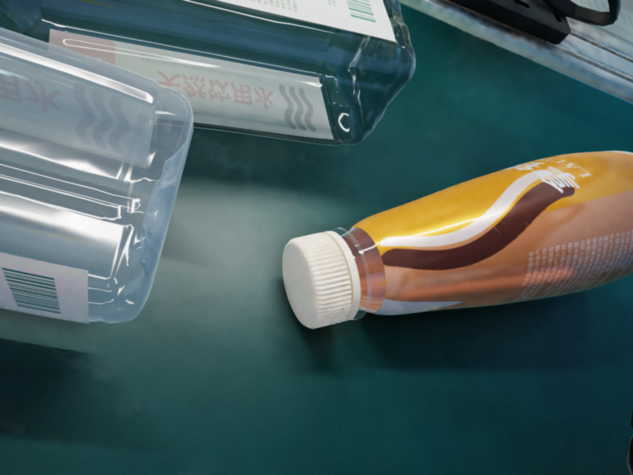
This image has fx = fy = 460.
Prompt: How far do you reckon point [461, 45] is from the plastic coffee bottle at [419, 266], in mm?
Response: 207mm

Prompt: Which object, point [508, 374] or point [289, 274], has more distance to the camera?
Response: point [508, 374]

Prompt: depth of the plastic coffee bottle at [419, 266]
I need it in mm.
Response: 146mm

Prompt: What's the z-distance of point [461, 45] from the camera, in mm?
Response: 295mm

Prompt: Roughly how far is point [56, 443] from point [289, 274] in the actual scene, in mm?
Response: 81mm

